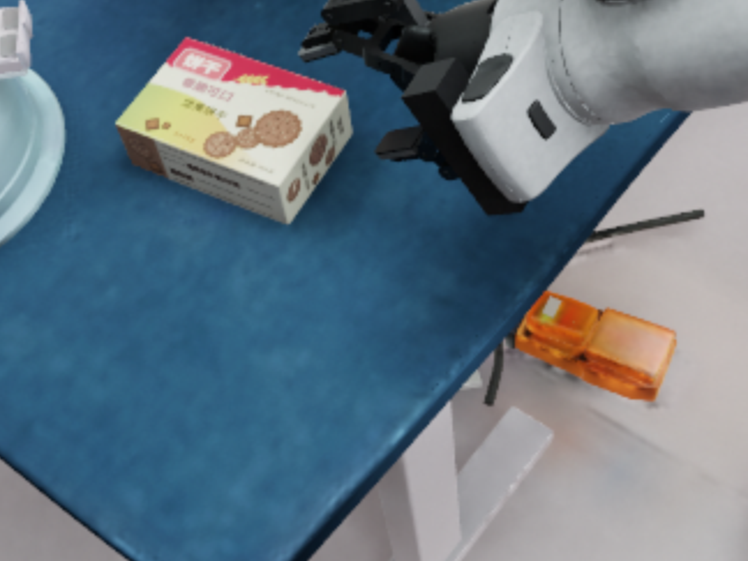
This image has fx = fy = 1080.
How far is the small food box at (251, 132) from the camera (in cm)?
84.1
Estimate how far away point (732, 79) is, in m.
0.49
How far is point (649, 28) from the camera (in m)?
0.50
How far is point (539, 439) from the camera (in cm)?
145.7
